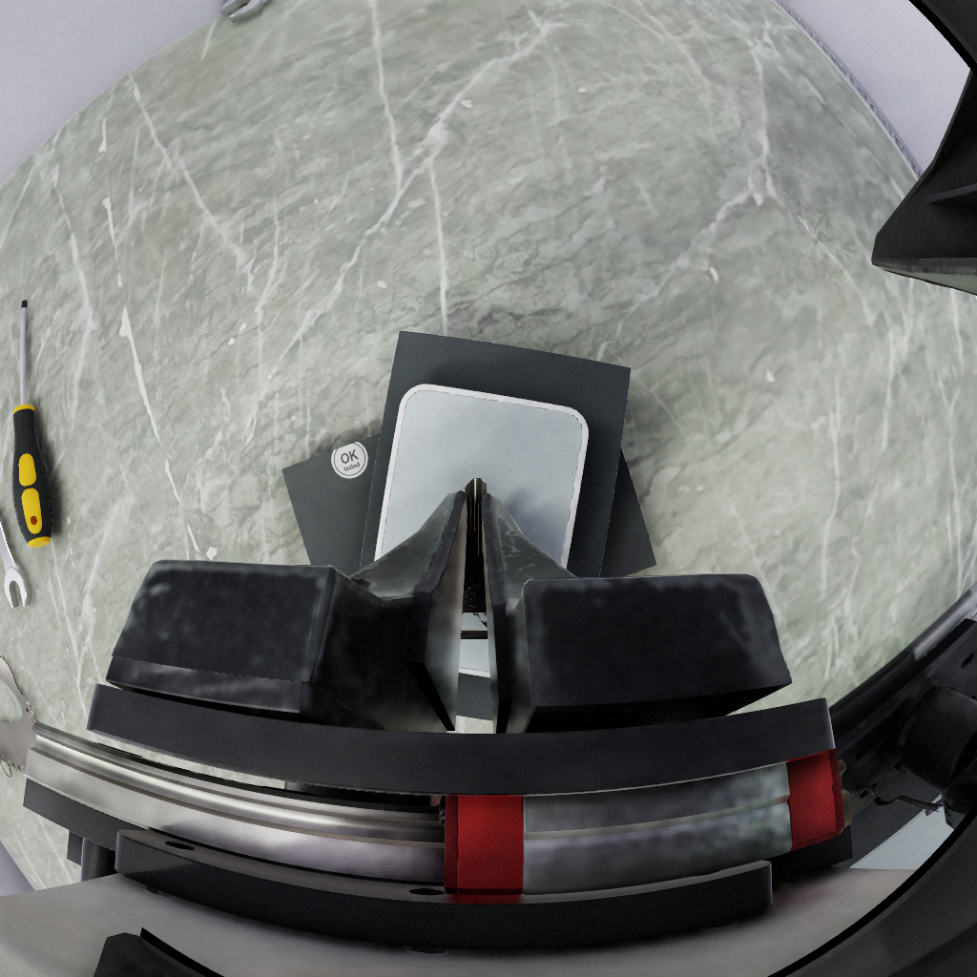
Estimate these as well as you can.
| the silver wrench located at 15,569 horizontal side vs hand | left |
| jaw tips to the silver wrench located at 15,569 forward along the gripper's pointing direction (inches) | 0.5 |
